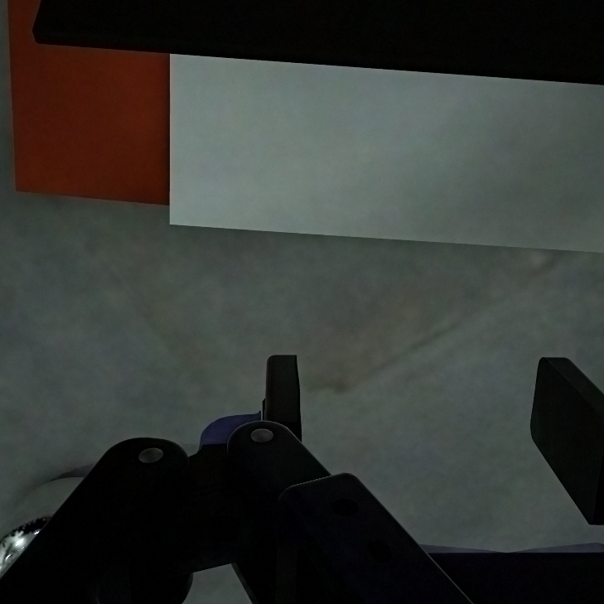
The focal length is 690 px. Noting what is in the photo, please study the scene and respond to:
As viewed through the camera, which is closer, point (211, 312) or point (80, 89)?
point (80, 89)

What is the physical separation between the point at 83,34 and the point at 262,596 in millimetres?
91

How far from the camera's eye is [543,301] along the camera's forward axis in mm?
348

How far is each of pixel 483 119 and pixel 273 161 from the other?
2.75 inches

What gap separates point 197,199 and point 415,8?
13.8 cm

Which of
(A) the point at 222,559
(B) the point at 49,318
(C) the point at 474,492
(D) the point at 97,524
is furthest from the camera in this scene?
(C) the point at 474,492

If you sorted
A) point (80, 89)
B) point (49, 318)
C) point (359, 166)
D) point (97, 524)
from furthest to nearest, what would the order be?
point (49, 318), point (80, 89), point (359, 166), point (97, 524)

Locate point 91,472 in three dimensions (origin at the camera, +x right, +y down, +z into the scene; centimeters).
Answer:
(-3.3, 2.7, 10.9)

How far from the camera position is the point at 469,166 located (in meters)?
0.23

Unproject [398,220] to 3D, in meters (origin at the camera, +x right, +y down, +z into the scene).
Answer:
(0.033, -0.028, 0.238)

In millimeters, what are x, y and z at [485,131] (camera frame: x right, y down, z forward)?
(60, -56, 227)

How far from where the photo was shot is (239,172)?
0.23 m

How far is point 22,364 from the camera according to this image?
1.136 feet

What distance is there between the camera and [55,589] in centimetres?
8.4

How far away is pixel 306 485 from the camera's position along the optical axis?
0.324 feet

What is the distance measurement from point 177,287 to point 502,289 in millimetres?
159

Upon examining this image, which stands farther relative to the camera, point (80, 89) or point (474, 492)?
point (474, 492)

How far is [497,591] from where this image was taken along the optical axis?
3.50 inches

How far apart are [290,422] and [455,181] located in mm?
132

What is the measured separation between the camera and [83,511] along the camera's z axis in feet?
0.33

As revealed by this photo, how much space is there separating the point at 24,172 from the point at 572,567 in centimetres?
24.1

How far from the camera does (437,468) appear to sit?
0.38 m

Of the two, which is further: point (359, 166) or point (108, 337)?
point (108, 337)
